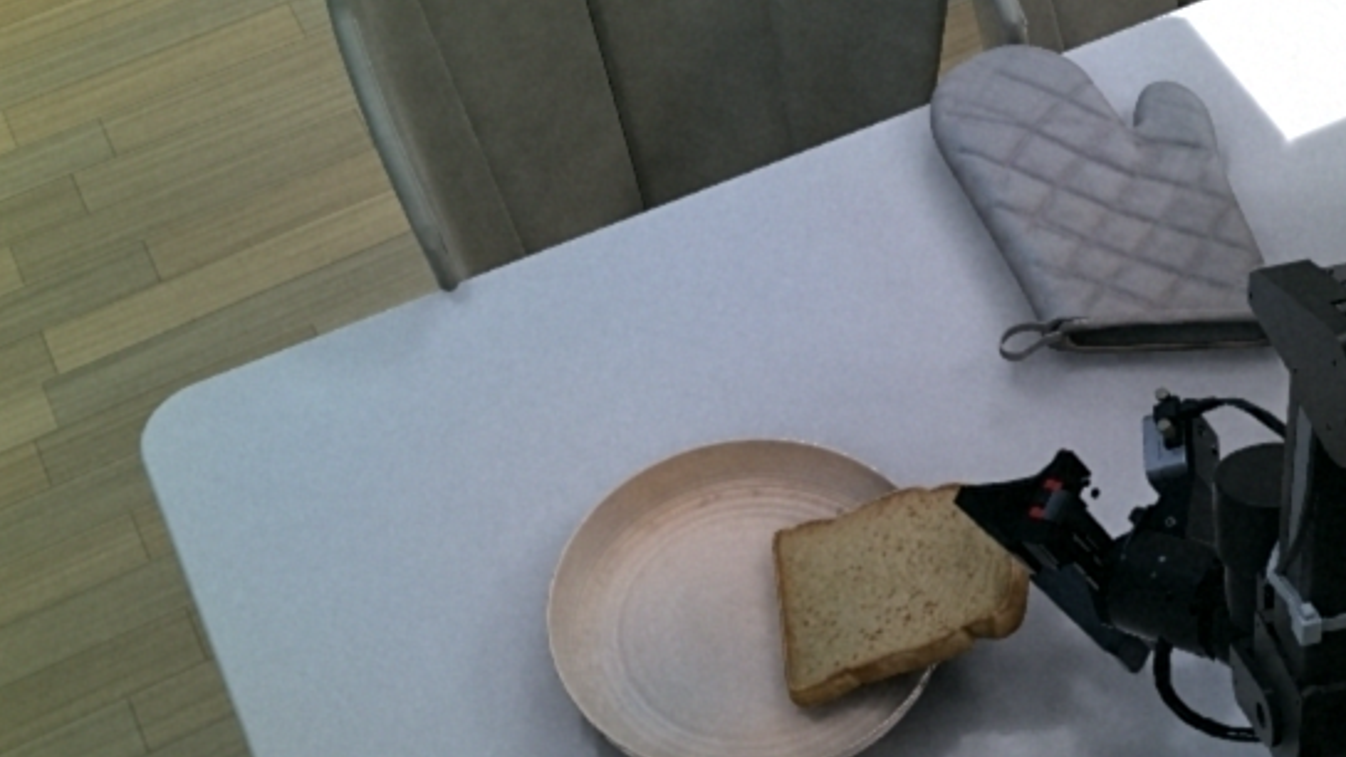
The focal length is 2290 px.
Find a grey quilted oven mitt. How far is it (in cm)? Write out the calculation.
Location: (1008, 115)
Opposite edges: (992, 239), (1224, 168)
Size in the image = √((1224 − 992)² + (239 − 168)²) = 243 px
Actual size ≈ 15.7 cm
Depth = focal length × actual size ÷ size in the image = 2290 × 15.7 ÷ 243 = 148.0 cm
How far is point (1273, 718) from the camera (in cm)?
105.6
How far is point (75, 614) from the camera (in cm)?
223.7
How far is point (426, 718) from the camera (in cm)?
129.6
